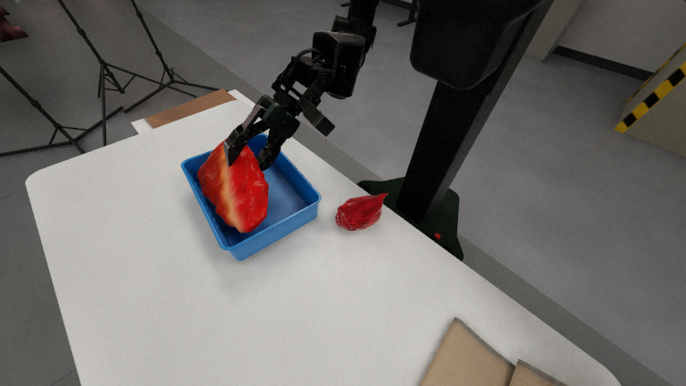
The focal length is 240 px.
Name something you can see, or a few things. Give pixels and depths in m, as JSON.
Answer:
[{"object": "red bag", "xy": [356, 207], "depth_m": 0.493}, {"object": "red package", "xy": [233, 198], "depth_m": 0.493}]

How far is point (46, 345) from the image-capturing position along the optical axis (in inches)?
41.07

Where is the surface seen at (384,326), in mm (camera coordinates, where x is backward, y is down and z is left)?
(-431, 236, -73)

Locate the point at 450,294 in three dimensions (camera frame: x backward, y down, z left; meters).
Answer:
(-0.473, 0.197, -0.209)

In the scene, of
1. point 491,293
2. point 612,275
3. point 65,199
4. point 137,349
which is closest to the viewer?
point 137,349

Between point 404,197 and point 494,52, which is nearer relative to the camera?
point 494,52

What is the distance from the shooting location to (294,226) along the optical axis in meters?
0.527

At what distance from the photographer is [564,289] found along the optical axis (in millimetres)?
1295

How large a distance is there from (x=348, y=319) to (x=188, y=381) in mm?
261

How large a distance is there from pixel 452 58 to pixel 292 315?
0.594 m

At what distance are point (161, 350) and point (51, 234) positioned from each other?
1.259 feet

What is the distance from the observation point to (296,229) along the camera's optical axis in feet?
1.782

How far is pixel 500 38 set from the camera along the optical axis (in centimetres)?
46.0

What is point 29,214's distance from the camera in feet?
4.730

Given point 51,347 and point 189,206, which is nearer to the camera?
point 189,206

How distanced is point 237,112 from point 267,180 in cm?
36.7

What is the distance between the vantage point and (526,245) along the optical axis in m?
1.454

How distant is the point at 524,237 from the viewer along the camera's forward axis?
1489 millimetres
